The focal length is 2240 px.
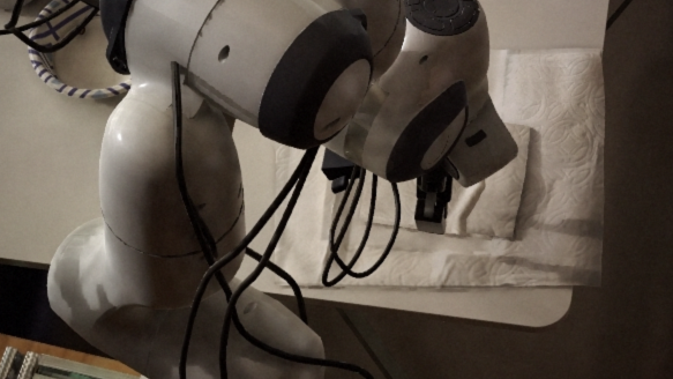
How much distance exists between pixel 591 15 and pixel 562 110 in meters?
0.129

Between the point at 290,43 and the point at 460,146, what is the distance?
0.525 meters

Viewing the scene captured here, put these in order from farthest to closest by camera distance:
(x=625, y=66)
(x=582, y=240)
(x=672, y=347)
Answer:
(x=625, y=66)
(x=672, y=347)
(x=582, y=240)

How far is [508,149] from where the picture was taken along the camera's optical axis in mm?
2104

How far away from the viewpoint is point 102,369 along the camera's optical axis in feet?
7.360

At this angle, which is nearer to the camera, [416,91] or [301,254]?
[416,91]

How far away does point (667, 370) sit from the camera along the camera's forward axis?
3.046 meters

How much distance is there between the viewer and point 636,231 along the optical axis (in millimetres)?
3151

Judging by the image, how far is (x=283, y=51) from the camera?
1598 mm

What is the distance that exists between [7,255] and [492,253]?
504mm

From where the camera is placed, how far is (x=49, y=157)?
239.5 centimetres

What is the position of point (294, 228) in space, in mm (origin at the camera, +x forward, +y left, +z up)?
(2337, 43, -40)

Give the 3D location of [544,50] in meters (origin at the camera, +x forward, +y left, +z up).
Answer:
(2.430, -0.225, 0.151)

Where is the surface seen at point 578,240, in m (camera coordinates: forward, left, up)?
(2.313, -0.250, -0.053)

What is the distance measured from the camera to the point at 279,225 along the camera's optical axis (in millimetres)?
1649

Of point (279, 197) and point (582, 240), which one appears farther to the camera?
point (582, 240)

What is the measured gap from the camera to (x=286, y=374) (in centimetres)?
181.9

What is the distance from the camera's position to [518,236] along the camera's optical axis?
2321 mm

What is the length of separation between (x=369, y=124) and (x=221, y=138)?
1.180ft

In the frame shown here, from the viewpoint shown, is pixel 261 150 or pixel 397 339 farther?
pixel 397 339

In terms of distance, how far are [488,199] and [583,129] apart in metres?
0.131

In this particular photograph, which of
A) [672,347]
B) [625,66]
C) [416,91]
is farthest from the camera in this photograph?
[625,66]

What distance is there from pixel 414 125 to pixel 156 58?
0.397 m
